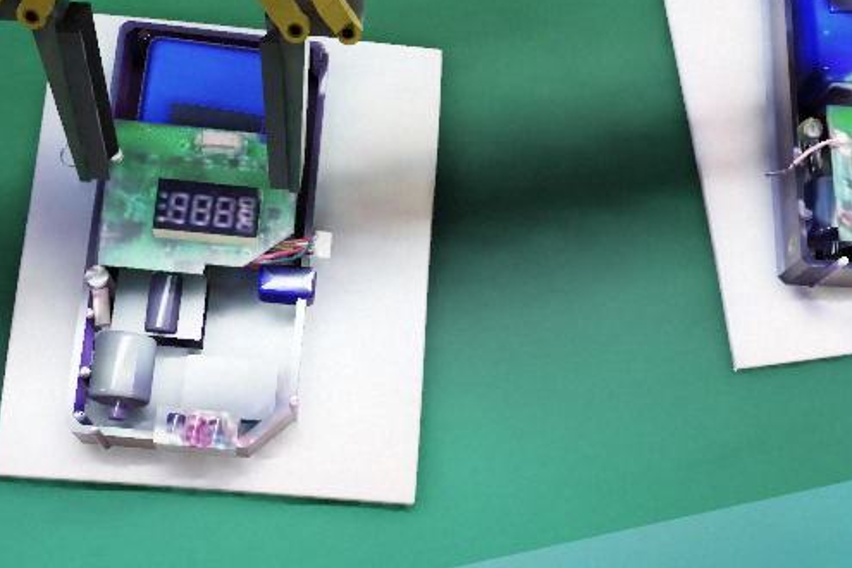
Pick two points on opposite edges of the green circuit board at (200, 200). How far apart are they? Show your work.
Physical size ≈ 8.4 cm
Edge pixels: (105, 191), (295, 210)
Apparent size = √((295 − 105)² + (210 − 191)²) = 191 px
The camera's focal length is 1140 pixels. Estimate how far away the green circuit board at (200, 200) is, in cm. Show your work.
Depth = focal length × physical size / apparent size = 1140 × 8.4 / 191 = 50.1 cm
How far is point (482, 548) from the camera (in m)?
0.535
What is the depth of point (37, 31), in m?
0.407
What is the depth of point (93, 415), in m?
0.521
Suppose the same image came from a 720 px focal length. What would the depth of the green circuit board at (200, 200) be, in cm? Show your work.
Depth = focal length × physical size / apparent size = 720 × 8.4 / 191 = 31.7 cm
